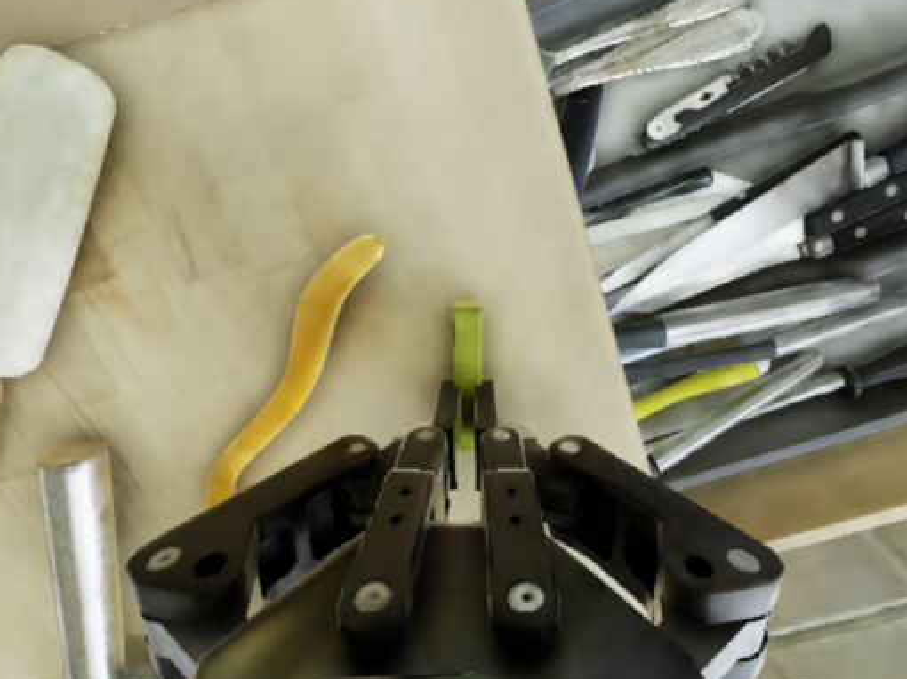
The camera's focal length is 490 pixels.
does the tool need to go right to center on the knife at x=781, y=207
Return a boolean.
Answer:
true
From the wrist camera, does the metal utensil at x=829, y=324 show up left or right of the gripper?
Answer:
right
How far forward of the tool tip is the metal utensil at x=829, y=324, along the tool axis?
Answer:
approx. 6.3 inches
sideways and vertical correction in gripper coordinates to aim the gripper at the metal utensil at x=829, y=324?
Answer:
9.8 inches right and 0.9 inches down
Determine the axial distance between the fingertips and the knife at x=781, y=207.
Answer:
approx. 6.7 inches
